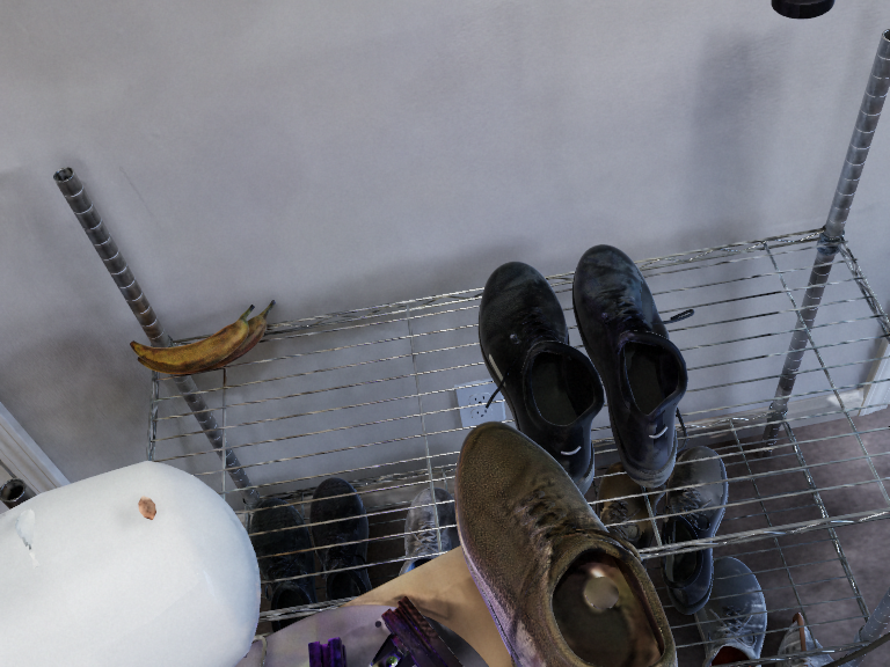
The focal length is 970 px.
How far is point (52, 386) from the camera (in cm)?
133.9
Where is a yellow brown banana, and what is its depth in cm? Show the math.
Pixel: (181, 360)
Edge pixels: (146, 361), (248, 330)
Span in pixels = sqrt((248 - 146)^2 + (361 - 330)^2) = 107 px
Physical span: about 13.1 cm
Depth = focal length * physical span / span in pixels = 970 * 13.1 / 107 = 118.8 cm
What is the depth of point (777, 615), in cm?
153.4
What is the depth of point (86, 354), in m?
1.300
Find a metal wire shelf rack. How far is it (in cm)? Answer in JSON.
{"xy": [875, 99], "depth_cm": 105.5}
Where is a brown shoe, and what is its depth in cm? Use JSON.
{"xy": [537, 535], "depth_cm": 71.4}
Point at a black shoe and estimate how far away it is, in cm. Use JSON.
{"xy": [520, 360], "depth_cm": 108.0}
